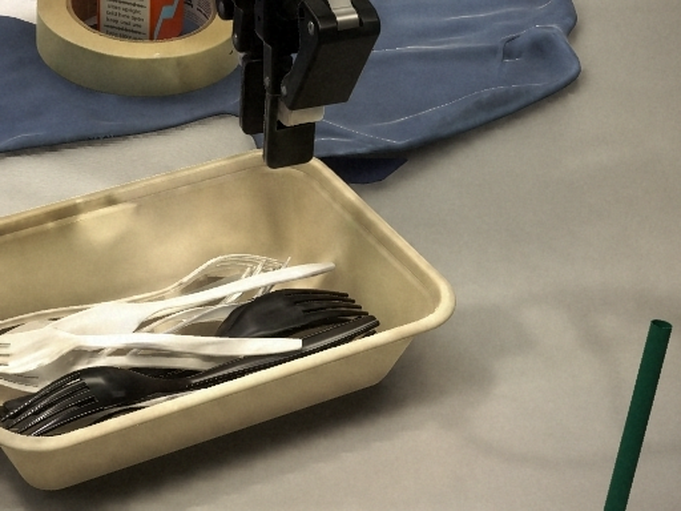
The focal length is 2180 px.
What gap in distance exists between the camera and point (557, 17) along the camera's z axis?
4.047 feet

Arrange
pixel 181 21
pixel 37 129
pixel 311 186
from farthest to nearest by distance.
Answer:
pixel 181 21
pixel 37 129
pixel 311 186

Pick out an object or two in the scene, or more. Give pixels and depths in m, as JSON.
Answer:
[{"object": "white plastic fork", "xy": [41, 343], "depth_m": 0.936}, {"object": "drinking straw", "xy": [640, 398], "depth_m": 0.608}, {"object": "black plastic fork", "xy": [285, 310], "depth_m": 0.957}, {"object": "black cutlery", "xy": [95, 378], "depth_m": 0.897}]

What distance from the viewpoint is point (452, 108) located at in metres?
1.136

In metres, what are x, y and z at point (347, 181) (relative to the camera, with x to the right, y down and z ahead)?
(0.004, -0.037, 1.095)

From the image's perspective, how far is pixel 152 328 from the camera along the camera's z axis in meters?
0.962

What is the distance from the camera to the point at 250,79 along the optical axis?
37.35 inches

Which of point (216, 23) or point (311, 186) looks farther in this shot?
point (216, 23)

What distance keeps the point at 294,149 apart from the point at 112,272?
0.368 feet

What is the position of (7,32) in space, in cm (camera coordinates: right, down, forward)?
(-18.0, -12.1, 118.1)

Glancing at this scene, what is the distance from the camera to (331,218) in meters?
1.004

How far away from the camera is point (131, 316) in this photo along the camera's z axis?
0.958 m

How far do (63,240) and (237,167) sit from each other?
0.305 feet

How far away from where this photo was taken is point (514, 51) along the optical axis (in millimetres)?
1205

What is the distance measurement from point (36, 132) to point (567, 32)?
0.312 m

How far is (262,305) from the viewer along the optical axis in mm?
961

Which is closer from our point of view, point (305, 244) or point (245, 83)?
point (245, 83)

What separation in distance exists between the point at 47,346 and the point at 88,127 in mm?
204
